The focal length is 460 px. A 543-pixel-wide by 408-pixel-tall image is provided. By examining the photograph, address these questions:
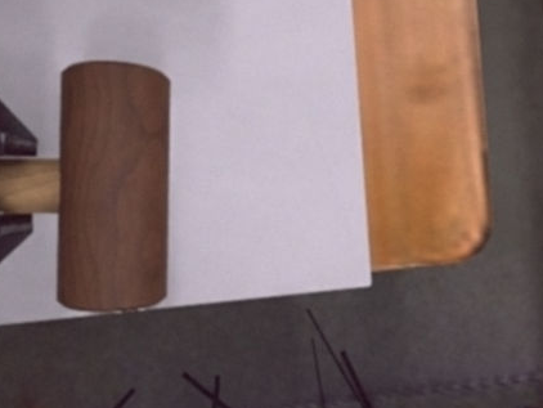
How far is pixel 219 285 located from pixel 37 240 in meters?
0.088

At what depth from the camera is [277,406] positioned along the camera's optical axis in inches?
33.23

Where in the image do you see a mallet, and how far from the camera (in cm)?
(107,171), 13.2 cm

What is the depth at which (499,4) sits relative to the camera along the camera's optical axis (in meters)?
0.909

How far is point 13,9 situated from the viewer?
19.9 centimetres

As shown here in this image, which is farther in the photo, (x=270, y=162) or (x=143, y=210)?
(x=270, y=162)

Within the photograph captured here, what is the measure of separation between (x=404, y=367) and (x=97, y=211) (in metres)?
0.865

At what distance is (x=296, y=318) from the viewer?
847mm

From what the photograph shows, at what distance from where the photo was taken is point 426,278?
0.892 m

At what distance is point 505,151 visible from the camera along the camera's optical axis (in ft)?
3.005

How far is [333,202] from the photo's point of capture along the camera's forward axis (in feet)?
0.753

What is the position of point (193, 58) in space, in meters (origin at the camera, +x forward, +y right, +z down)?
(0.215, -0.038, -0.070)

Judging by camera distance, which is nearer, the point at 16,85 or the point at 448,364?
the point at 16,85

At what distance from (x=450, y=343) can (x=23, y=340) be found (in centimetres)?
77.6

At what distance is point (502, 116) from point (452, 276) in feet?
1.052

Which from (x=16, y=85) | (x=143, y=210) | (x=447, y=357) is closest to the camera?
(x=143, y=210)

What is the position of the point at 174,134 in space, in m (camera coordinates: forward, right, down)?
(0.214, -0.047, -0.034)

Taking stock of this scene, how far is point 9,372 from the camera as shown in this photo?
0.757 meters
